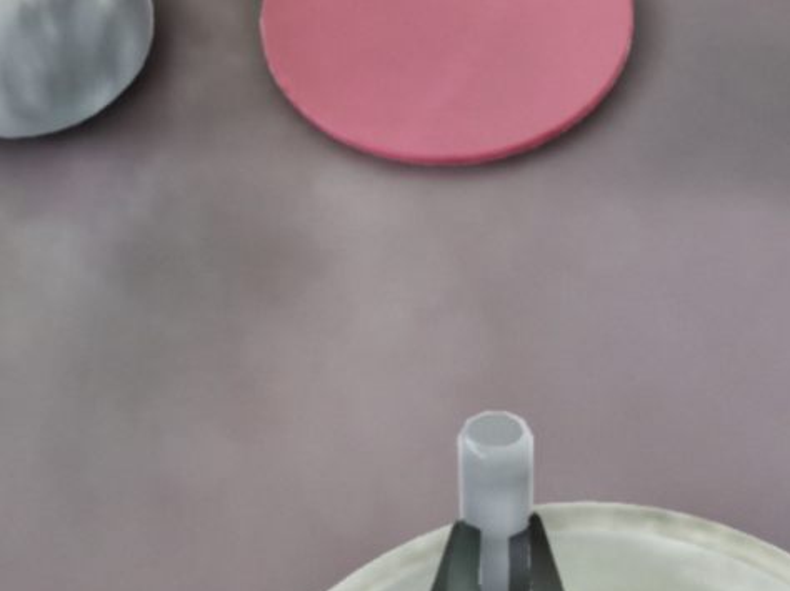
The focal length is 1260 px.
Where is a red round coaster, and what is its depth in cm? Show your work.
Location: (364, 40)
Opposite edges: (260, 21), (632, 21)
Size in pixels = 632 - 260 = 372 px
Real size ≈ 9.0 cm
Distance from the camera = focal length × real size / size in pixels = 1260 × 9.0 / 372 = 30.5 cm
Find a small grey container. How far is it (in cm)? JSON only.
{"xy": [27, 5], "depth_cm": 26.3}
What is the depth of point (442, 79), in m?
0.30
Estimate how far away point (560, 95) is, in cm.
29.3
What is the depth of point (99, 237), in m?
0.28
